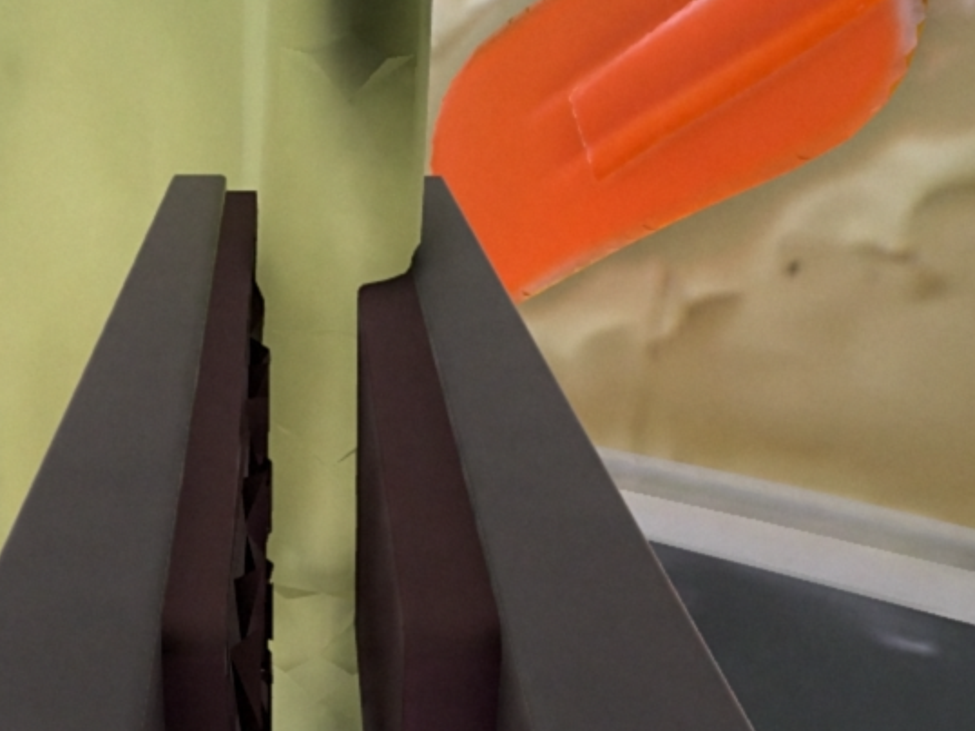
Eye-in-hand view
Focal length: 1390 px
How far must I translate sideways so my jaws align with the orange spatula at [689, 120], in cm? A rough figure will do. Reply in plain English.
Centering the tool tip on the orange spatula at [689, 120] calls for a sideways translation of 6 centimeters to the right.
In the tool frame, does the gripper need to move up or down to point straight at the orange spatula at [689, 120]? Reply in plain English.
In the gripper frame, the vertical direction toward the orange spatula at [689, 120] is down.
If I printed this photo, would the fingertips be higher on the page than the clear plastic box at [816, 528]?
Yes.
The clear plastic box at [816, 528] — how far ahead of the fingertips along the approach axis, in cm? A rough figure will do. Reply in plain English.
The remaining forward travel before the fingers are even with the clear plastic box at [816, 528] is 8 centimeters.
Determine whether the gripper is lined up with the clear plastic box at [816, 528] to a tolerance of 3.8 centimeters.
no
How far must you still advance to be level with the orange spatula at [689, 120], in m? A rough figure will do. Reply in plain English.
Counting only the direction the gripper points, the orange spatula at [689, 120] is ahead of the jaw tips by 0.12 meters.
